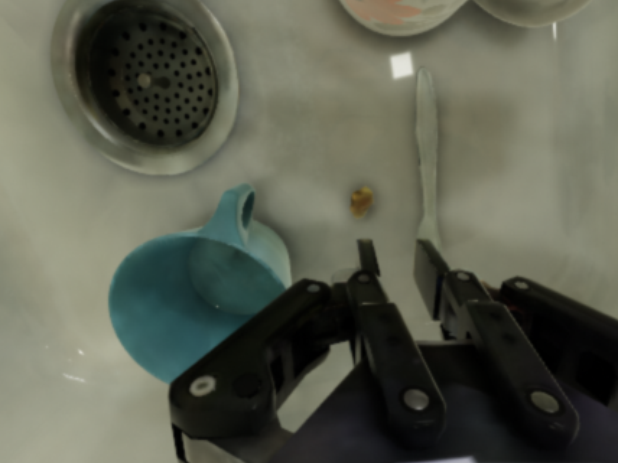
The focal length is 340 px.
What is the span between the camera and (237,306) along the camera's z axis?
24.4cm

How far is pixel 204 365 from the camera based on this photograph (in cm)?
8.7

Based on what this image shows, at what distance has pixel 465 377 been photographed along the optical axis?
0.082 meters

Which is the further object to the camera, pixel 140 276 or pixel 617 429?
pixel 140 276

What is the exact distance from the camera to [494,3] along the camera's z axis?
15.4 centimetres

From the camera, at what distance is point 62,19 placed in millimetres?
210

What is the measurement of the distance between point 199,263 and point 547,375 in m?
0.205

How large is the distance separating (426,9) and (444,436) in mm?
144

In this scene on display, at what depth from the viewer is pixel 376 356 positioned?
0.264 feet

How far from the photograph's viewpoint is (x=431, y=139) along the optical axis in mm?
197

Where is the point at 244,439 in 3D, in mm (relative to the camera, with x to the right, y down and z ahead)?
(-13, 45, 79)

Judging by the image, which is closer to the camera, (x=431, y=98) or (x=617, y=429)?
(x=617, y=429)

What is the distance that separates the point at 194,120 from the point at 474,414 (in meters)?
0.235

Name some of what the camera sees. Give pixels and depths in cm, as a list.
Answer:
- utensil (425, 103): 19.1 cm

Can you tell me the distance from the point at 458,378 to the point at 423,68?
0.551 ft

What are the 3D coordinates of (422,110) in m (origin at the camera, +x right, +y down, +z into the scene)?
(0.067, -0.072, 0.193)

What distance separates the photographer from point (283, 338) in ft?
0.331

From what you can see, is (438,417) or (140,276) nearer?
(438,417)
